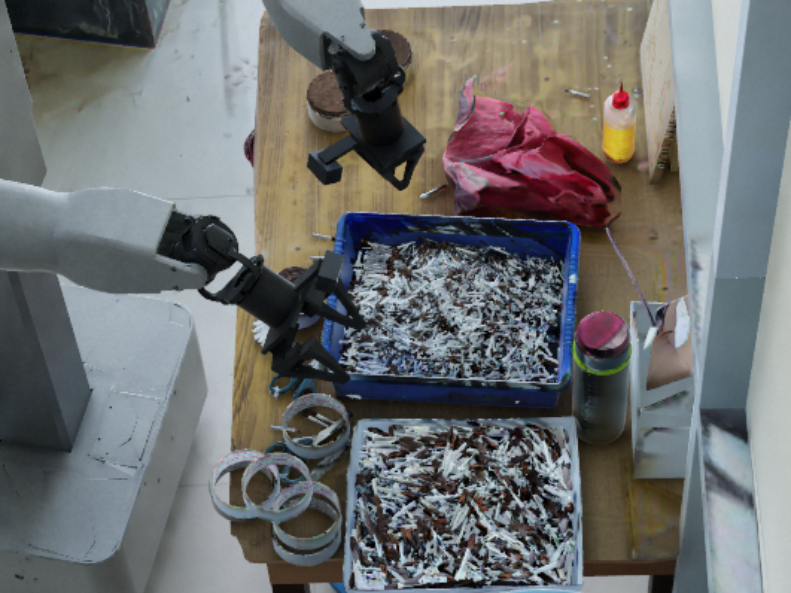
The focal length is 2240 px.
What does the empty white ring at (x=297, y=449) measure across? No need to be exact. 0.1 m.
What's the camera's distance to the blue rectangular tub at (x=475, y=392)? No need to be exact. 2.8 m.
Give the depth of the empty white ring at (x=297, y=449) relative to the camera. No need to be exact. 2.8 m.
Tell me the distance from the camera to the red cloth at (x=516, y=161). No need to be exact. 2.9 m.
